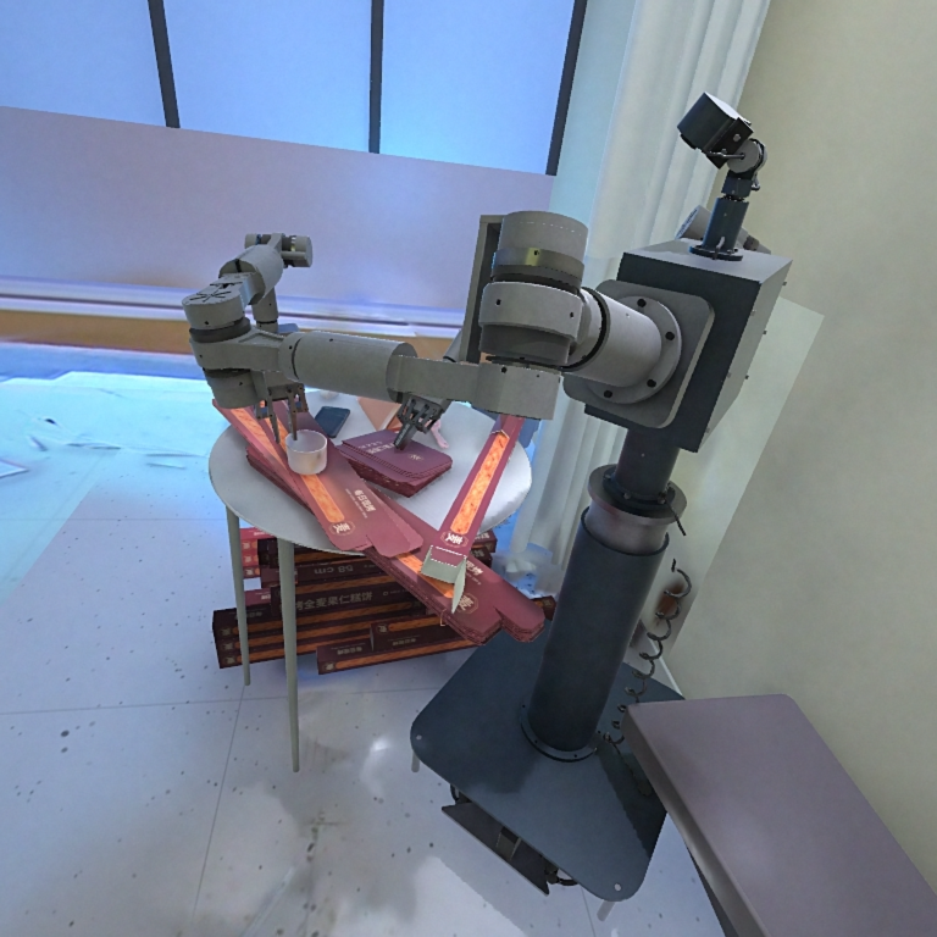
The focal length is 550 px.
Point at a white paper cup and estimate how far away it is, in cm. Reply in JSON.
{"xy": [306, 449], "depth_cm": 110.2}
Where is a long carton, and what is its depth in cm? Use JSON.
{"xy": [372, 609], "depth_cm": 160.9}
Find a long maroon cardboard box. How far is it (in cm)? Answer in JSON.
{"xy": [471, 503], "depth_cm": 94.8}
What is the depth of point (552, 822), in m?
1.062
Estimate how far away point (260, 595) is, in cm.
157.0
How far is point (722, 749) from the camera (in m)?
1.027
